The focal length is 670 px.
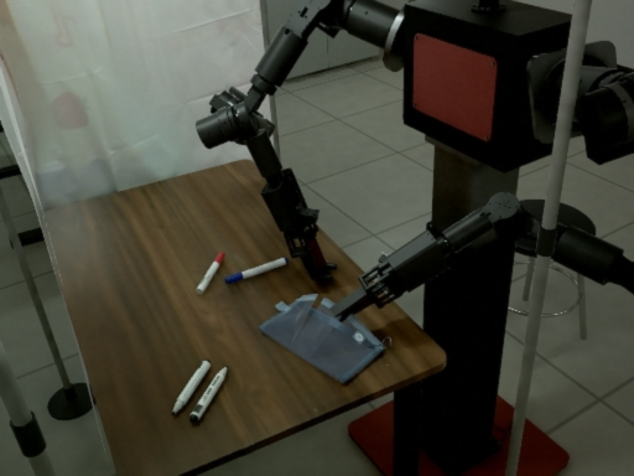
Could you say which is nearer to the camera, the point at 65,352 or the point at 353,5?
the point at 353,5

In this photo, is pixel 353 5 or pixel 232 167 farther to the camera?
pixel 232 167

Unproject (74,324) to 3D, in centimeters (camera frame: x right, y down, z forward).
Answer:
(-49.9, 17.7, 137.7)

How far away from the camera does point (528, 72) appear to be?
115.0 cm

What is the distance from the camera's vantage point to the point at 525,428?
6.517 feet

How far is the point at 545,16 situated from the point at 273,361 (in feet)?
2.668

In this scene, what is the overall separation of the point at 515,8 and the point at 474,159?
29.9 centimetres

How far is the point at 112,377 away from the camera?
1.239m

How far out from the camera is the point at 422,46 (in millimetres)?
1361

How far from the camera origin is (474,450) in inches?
74.15

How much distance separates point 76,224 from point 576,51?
4.209 ft

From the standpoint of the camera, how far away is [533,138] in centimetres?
128.8

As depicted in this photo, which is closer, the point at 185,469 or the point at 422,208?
the point at 185,469

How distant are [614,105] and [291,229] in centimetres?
64.5

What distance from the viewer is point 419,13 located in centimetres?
134.3

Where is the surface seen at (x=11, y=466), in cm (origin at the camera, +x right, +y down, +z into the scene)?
(-91.8, 68.7, 200.9)

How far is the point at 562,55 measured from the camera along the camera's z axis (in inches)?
44.85
